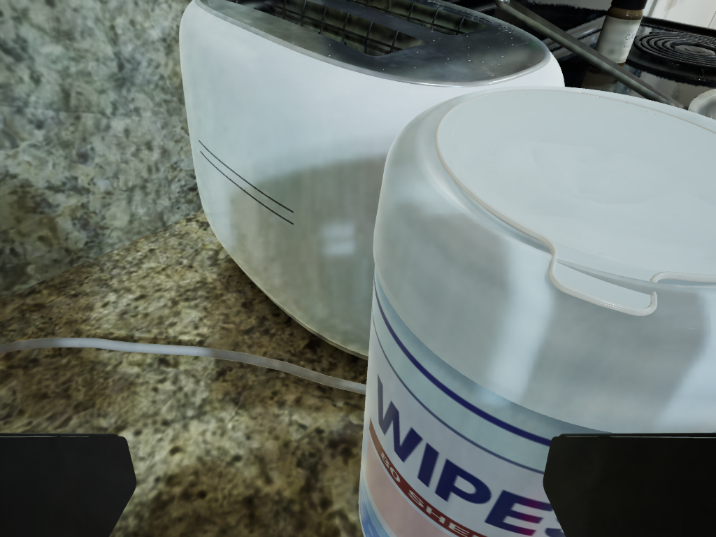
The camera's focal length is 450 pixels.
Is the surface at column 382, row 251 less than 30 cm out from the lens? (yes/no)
yes
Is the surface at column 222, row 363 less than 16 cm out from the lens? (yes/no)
no
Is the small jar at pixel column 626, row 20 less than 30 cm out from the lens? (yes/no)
no
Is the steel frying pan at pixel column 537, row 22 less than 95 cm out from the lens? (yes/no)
yes
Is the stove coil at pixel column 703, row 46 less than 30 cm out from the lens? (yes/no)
no
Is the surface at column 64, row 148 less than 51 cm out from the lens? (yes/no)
yes
